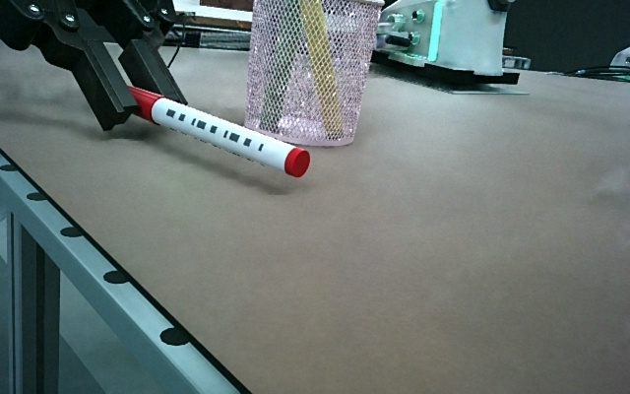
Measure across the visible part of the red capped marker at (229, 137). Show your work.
Physical span: about 1.4 cm
Edges: (225, 149), (235, 124)
Apparent span = sqrt((235 - 225)^2 + (149 - 124)^2) = 27 px
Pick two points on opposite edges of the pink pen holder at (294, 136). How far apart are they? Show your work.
Physical span: about 8.0 cm
Edges: (248, 65), (366, 74)
Apparent span = sqrt((366 - 248)^2 + (74 - 65)^2) = 118 px
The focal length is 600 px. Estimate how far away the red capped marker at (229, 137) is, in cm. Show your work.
Distance = focal length * physical span / apparent span = 600 * 1.4 / 27 = 31.1 cm
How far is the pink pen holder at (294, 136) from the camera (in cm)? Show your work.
Distance = focal length * physical span / apparent span = 600 * 8.0 / 118 = 40.7 cm
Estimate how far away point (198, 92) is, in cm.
51.5
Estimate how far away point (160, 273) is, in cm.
19.9
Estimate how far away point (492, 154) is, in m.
0.46
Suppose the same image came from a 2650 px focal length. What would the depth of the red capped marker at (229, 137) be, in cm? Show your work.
Distance = focal length * physical span / apparent span = 2650 * 1.4 / 27 = 137.4 cm
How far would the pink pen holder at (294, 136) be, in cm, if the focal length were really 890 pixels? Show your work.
Distance = focal length * physical span / apparent span = 890 * 8.0 / 118 = 60.3 cm
